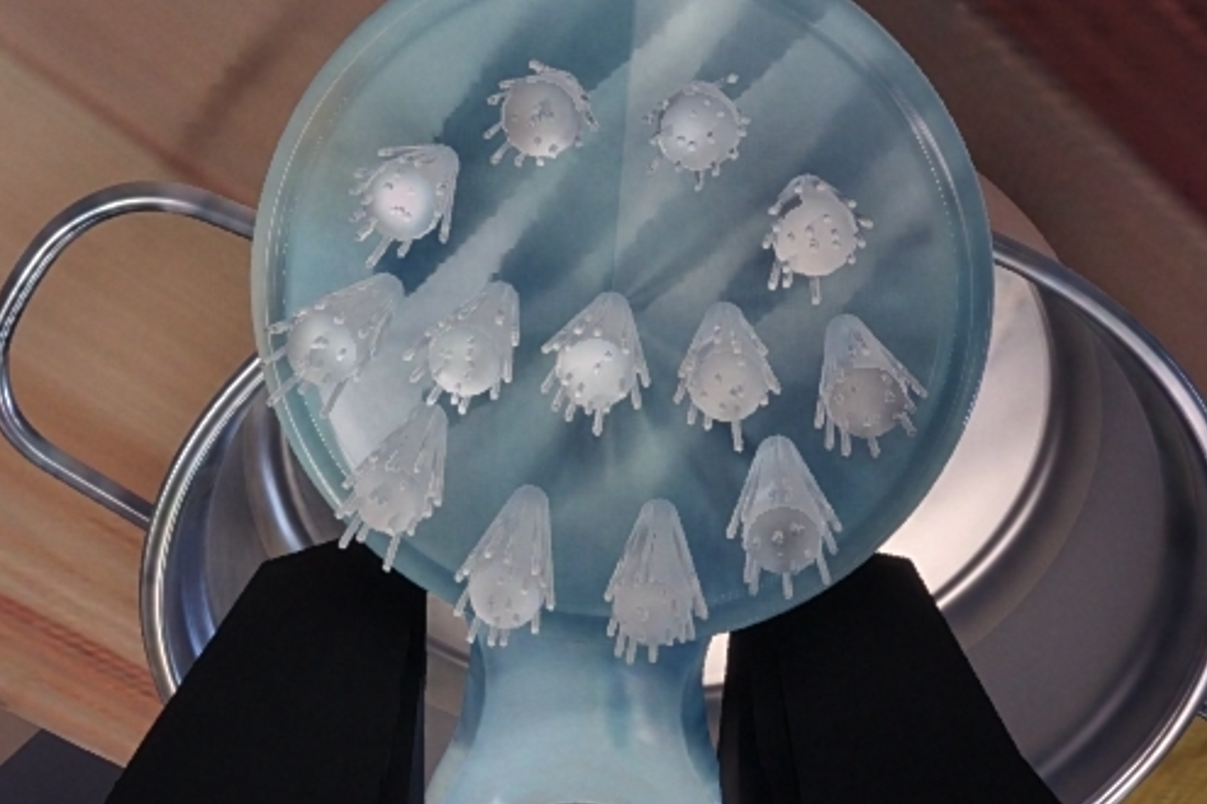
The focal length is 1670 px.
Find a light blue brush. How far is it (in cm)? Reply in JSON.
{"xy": [535, 215], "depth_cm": 9.0}
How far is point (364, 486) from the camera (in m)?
0.082
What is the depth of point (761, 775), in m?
0.094
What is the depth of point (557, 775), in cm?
13.0
